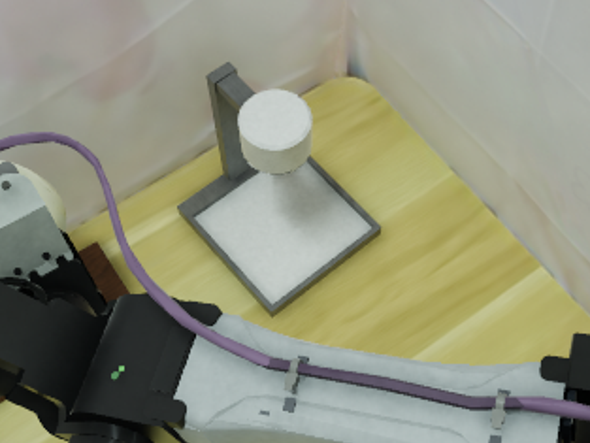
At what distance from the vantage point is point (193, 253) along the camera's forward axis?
0.91m

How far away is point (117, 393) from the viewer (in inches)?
16.75

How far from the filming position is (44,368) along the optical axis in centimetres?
45.7

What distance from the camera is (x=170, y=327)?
17.22 inches

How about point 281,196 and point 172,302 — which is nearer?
point 172,302

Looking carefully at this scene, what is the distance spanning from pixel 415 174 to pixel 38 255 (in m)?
0.50

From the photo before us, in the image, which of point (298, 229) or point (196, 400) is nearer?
point (196, 400)

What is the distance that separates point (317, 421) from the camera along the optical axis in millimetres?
393

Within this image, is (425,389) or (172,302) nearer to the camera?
(425,389)

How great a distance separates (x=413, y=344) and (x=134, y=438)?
0.47 meters

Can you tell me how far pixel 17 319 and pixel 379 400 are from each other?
0.20 metres

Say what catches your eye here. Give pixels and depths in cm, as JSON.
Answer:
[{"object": "grey framed stand", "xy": [257, 240], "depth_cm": 90.9}]

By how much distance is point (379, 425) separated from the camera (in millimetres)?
384

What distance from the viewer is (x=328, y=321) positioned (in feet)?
2.86

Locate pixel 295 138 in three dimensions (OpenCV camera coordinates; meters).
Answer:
(0.000, -0.071, 0.739)

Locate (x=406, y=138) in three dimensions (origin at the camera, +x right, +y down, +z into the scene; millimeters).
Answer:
(126, -94, 977)

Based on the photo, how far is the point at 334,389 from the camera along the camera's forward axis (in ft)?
1.30

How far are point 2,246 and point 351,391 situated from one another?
0.27 m
